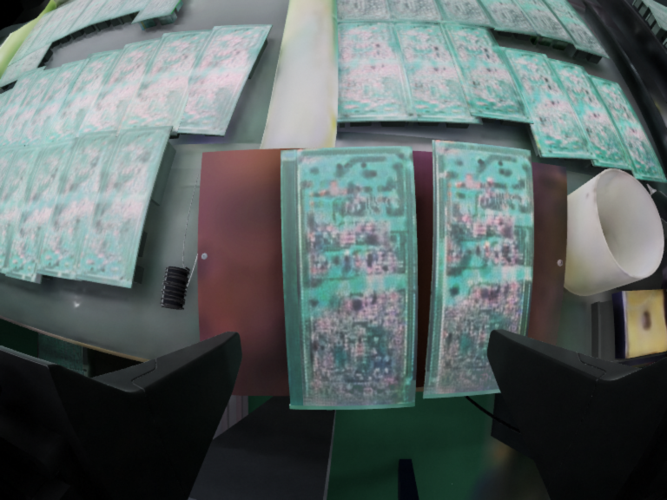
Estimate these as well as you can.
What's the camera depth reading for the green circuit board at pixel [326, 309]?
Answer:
169 millimeters.
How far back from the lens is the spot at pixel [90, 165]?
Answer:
238 millimeters.
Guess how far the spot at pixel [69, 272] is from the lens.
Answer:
210 millimeters.
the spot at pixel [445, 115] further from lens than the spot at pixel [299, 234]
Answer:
Yes.
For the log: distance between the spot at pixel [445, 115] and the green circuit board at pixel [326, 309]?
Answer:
184 millimeters.
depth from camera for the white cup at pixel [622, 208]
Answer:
197 millimeters.
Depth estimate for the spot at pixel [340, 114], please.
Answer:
244 millimeters.
